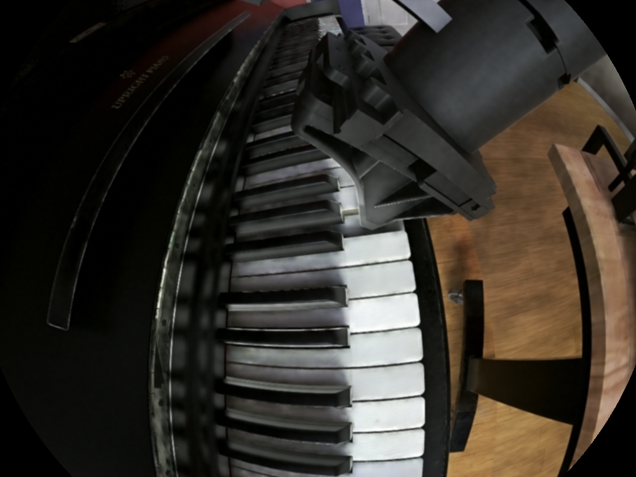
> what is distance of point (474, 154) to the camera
0.084m
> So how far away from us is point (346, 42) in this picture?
0.079m
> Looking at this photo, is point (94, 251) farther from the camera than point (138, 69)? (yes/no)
No
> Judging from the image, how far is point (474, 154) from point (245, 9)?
0.616m
